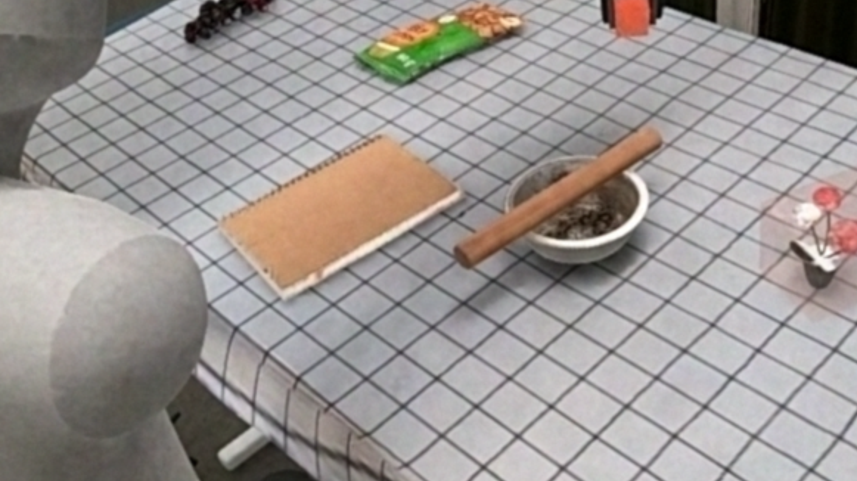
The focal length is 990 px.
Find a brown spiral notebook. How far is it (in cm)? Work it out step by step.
Position in the image: (370, 185)
Endpoints: (249, 261), (423, 161)
Size in pixels = √((423 − 249)² + (261 − 161)²) = 201 px
Real size ≈ 21.5 cm
Depth = focal length × real size / size in pixels = 990 × 21.5 / 201 = 105.9 cm
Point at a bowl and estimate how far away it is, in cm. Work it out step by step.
Position in the image: (624, 194)
Endpoints: (546, 258), (647, 193)
Size in pixels = √((647 − 546)² + (258 − 193)²) = 120 px
Real size ≈ 11.5 cm
Depth = focal length × real size / size in pixels = 990 × 11.5 / 120 = 94.9 cm
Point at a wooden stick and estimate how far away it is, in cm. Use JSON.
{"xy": [571, 194], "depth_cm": 93.0}
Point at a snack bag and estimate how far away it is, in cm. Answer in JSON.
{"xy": [416, 45], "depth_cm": 126.2}
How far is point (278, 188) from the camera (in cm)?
109.4
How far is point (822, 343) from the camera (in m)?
0.851
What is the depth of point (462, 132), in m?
1.148
